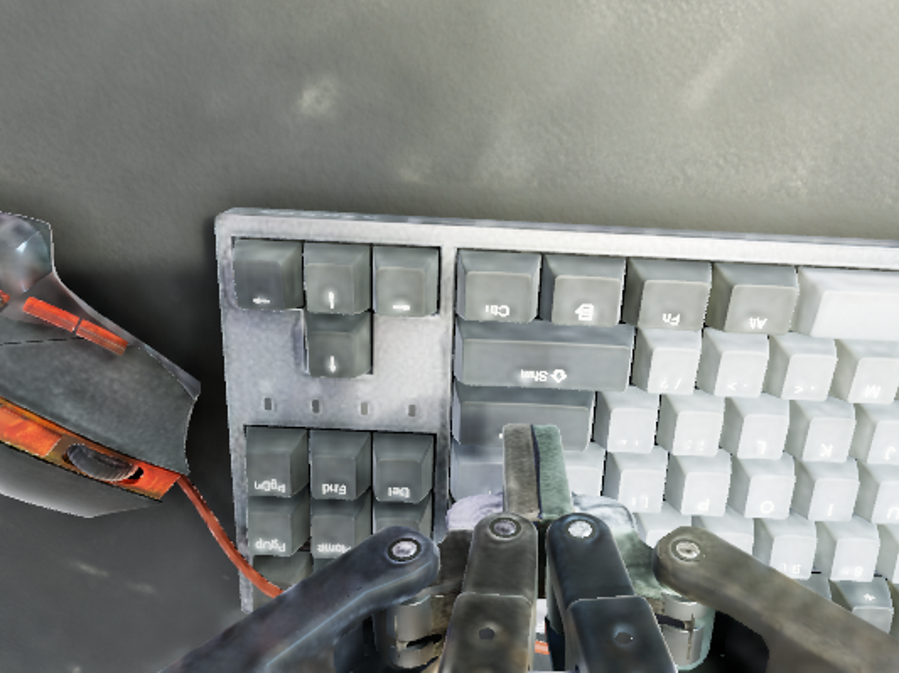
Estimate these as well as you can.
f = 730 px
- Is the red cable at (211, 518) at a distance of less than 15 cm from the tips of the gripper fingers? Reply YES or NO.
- YES.
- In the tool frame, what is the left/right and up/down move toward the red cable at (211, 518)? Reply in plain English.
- To center the red cable at (211, 518) on the tool axis, the gripper moves 9.9 cm to the left and 4.7 cm down.
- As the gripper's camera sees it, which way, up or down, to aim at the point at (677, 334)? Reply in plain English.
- Up, in the image.
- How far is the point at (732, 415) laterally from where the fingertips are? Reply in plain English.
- Approximately 6.1 cm to the right.
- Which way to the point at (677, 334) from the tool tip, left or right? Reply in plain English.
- Right, that's it.
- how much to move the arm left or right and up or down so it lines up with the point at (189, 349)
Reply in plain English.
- I'd say 10.7 cm to the left and 0.2 cm up.
